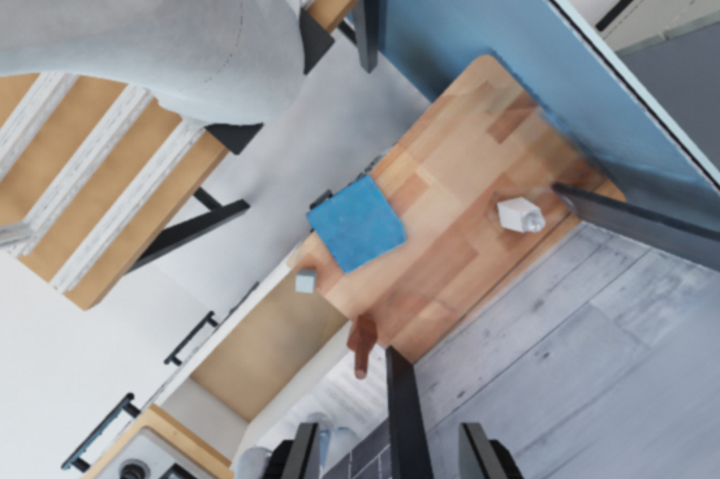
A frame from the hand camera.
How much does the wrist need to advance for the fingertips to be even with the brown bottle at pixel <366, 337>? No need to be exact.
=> The brown bottle at pixel <366, 337>: 31 cm.
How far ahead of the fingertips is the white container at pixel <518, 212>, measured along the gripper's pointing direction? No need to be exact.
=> Estimated 28 cm.
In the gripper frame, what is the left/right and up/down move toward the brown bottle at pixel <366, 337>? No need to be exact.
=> Go 1 cm left and 9 cm down.
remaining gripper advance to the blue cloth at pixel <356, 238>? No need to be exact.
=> 34 cm along the approach axis.
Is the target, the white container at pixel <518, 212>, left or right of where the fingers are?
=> Right.
